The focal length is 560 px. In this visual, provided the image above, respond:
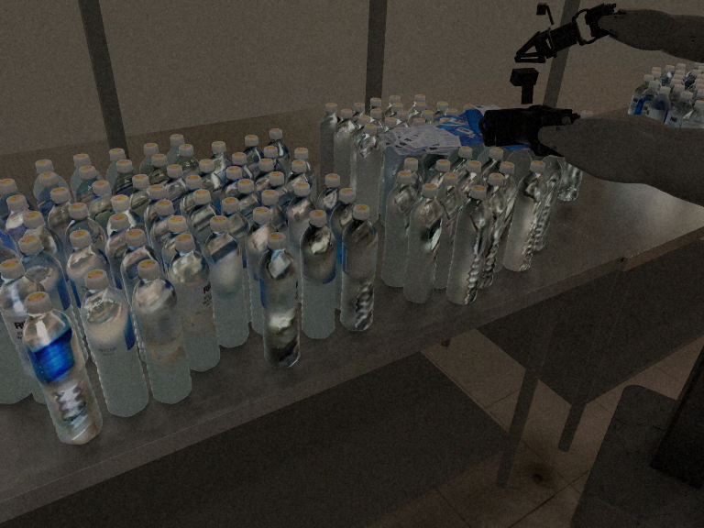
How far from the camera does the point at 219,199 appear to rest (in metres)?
1.098

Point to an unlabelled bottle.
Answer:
[421,252]

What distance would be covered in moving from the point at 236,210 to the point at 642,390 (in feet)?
4.737

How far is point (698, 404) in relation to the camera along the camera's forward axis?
1.345 m

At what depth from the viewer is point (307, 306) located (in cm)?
98.6

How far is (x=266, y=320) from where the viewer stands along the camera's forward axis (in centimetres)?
90.7

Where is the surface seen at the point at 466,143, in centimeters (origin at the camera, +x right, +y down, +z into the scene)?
(24.5, -25.9, 119.7)

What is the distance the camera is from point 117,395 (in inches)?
32.46

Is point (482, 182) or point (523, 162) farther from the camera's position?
point (523, 162)

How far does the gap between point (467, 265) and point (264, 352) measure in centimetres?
41.6

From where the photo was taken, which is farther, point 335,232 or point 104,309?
point 335,232

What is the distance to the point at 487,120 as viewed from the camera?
3.452ft

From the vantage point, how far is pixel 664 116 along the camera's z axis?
1.693m

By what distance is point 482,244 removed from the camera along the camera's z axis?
1.049 metres

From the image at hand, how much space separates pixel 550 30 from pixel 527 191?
0.610 meters

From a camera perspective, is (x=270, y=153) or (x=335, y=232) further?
(x=270, y=153)

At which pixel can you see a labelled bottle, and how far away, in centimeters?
[285, 286], 86.0 centimeters

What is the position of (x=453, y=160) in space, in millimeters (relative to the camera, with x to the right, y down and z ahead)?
(226, -230, 1244)

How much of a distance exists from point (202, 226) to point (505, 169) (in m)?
0.595
